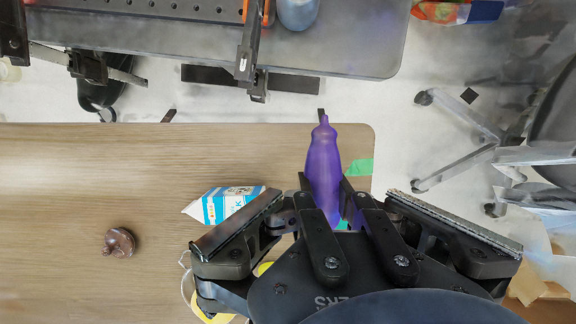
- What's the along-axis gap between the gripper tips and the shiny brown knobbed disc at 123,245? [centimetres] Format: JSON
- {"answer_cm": 9.6}
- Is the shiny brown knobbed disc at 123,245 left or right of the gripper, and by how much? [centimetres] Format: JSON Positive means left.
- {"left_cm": 26.6}
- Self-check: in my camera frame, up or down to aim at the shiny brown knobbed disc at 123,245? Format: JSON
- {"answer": "down"}
